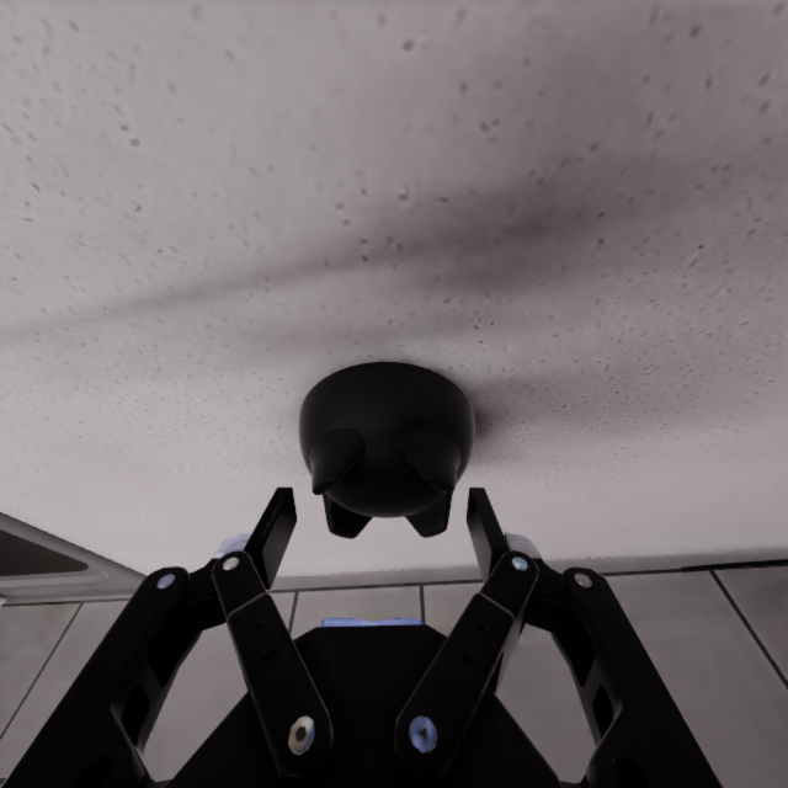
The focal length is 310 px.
Question: What's the grasp width for the black bowl at (355, 420) in metres?
Answer: 0.104

